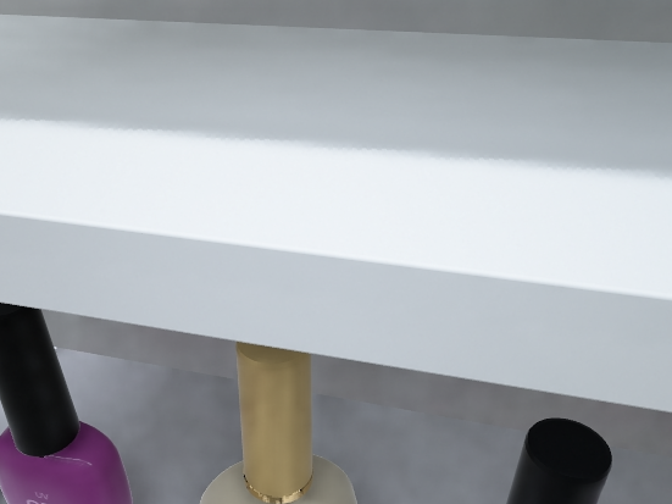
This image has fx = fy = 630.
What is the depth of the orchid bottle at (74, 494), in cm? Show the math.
Real size ≈ 3.3 cm
Endpoints: (6, 499), (130, 491)
Size in pixels = √((130 - 6)² + (499 - 491)²) = 124 px
Distance = focal length × real size / size in pixels = 630 × 3.3 / 124 = 16.8 cm
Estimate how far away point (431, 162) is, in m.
0.091
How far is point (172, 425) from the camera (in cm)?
22.7
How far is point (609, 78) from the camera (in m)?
0.124
